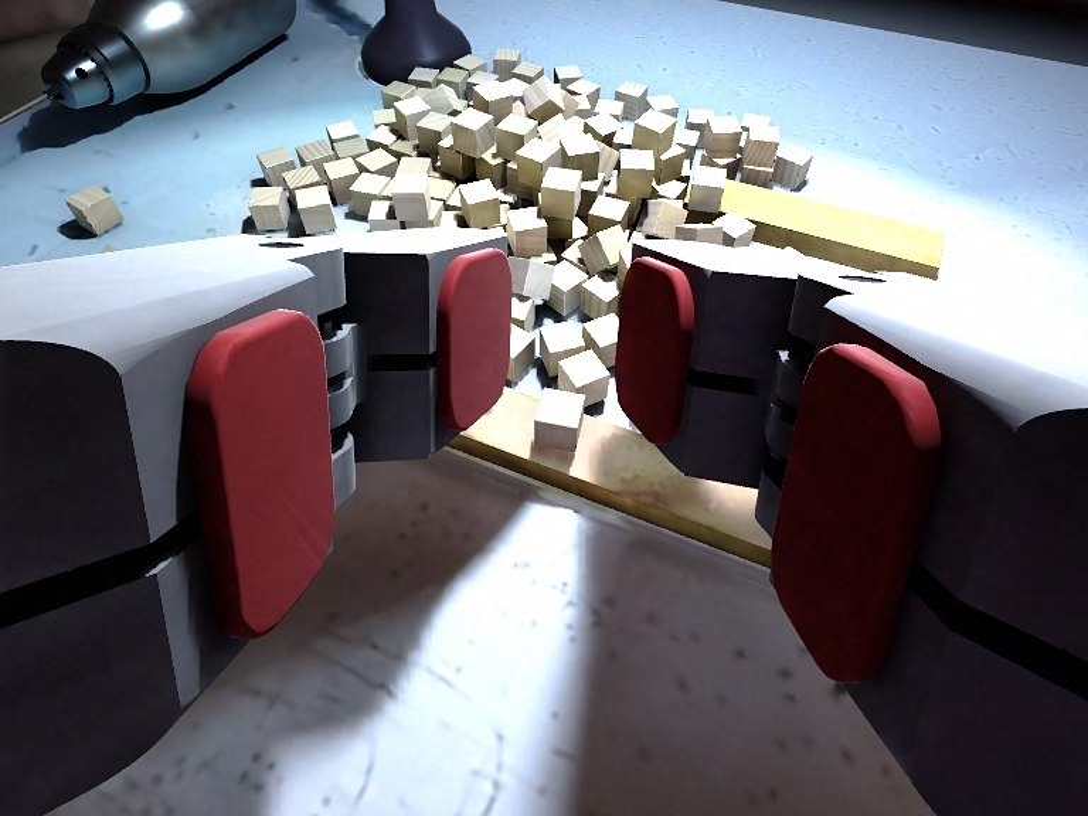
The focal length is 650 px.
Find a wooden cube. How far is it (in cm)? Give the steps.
Position in the image: (412, 193)
Edge pixels: (410, 174), (410, 220)
Span in pixels = 220 - 174 = 46 px
Real span ≈ 1.4 cm
Depth = focal length * real span / span in pixels = 650 * 1.4 / 46 = 19.8 cm
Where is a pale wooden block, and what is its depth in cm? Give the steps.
Position in the image: (553, 407)
Edge pixels: (552, 449), (564, 391)
Span in pixels = sqrt((564 - 552)^2 + (449 - 391)^2) = 59 px
Real span ≈ 1.4 cm
Depth = focal length * real span / span in pixels = 650 * 1.4 / 59 = 15.4 cm
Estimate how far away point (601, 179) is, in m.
0.202
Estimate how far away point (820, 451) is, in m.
0.066
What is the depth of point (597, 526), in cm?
15.3
